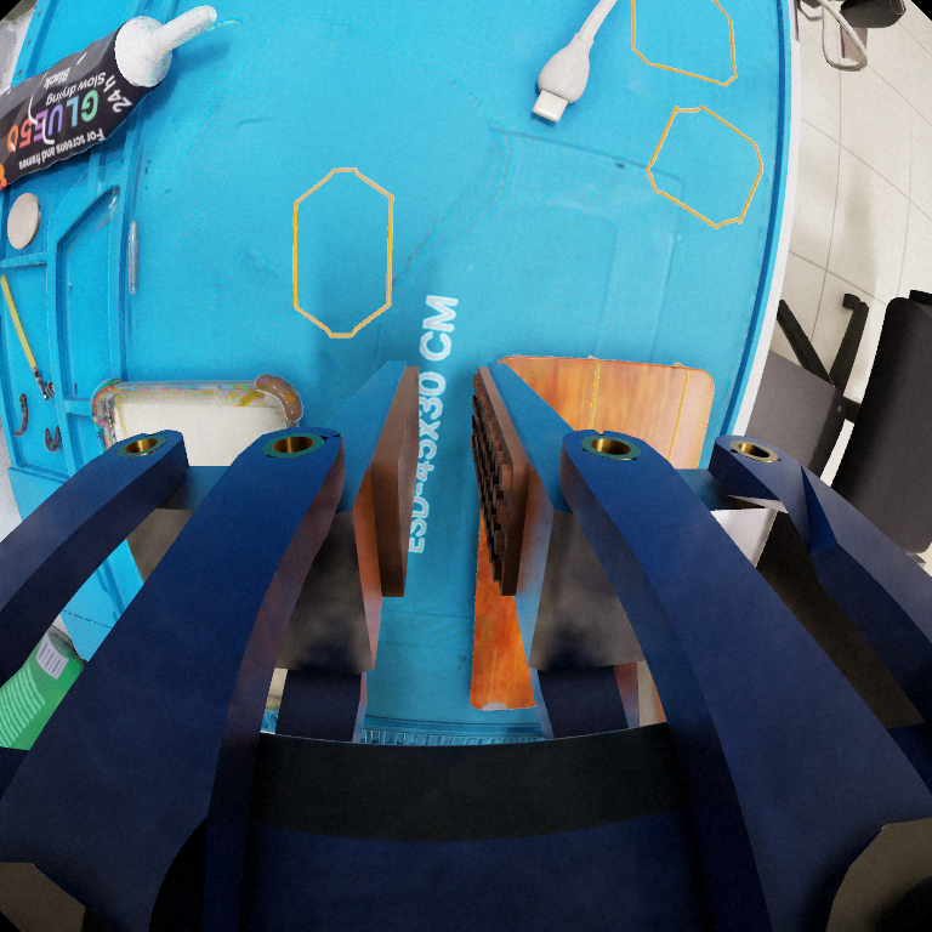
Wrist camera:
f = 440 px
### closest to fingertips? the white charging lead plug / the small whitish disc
The white charging lead plug.

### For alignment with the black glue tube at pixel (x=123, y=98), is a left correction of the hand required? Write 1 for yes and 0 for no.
1

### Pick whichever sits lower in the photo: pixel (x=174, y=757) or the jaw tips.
Pixel (x=174, y=757).

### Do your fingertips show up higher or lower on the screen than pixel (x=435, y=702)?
Higher.

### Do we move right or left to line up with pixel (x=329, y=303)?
Left.

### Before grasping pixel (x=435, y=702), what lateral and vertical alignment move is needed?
Left: 0.9cm, down: 16.1cm.

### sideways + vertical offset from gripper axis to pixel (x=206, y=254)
Left: 7.5cm, up: 4.4cm.

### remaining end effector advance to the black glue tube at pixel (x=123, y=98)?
About 1.9cm.

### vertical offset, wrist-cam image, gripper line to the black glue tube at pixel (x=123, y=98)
Up: 10.0cm.

